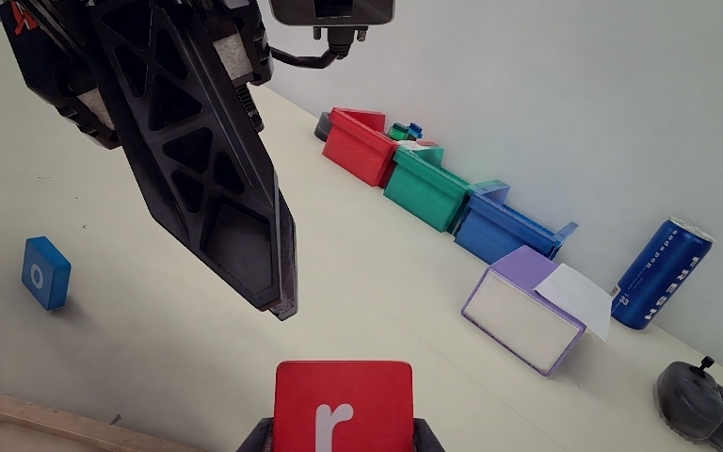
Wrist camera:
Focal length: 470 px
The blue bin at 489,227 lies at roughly 60 centimetres from the camera.
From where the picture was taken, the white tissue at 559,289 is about 45 centimetres away.
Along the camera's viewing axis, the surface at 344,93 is 88 centimetres out.
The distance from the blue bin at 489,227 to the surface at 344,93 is 42 centimetres.
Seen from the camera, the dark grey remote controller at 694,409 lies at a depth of 42 centimetres.
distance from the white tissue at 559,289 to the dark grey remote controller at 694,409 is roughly 15 centimetres
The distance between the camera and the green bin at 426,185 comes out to 64 centimetres.
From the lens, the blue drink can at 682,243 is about 56 centimetres away.
